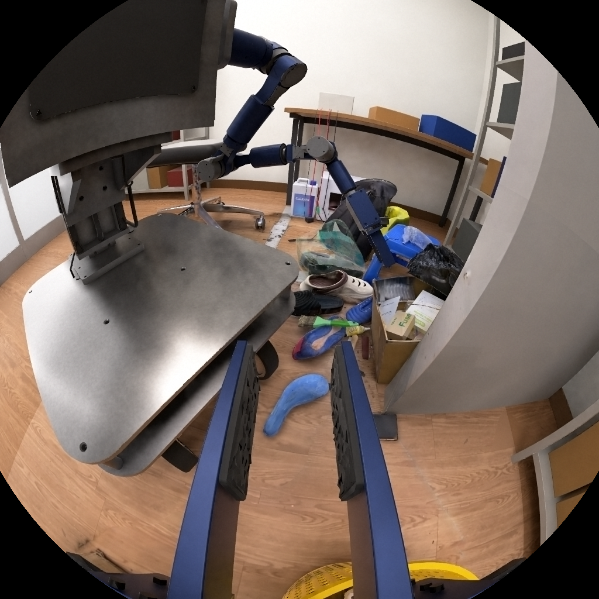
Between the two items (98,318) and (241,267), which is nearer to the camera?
(98,318)

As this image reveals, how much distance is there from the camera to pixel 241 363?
0.076m

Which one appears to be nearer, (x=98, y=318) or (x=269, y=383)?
(x=98, y=318)

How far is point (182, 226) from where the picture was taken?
555 mm

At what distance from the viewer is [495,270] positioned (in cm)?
27.5

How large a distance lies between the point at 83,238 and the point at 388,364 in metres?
0.822

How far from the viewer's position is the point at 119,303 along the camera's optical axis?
0.329 m

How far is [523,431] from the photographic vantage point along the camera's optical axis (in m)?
0.499

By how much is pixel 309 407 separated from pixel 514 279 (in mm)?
567

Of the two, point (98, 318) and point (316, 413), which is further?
point (316, 413)

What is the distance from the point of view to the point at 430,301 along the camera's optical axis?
2.063 feet

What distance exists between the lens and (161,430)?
0.266 metres

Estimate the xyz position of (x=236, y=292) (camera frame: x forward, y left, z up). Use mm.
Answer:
(380, 104, 11)

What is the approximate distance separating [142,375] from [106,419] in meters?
0.077

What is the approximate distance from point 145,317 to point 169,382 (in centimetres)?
12.8

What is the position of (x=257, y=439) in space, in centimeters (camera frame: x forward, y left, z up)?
(52.4, 10.7, -35.3)

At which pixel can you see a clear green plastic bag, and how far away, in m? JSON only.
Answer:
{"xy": [337, 247], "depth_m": 0.978}

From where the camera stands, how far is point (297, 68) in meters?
0.320
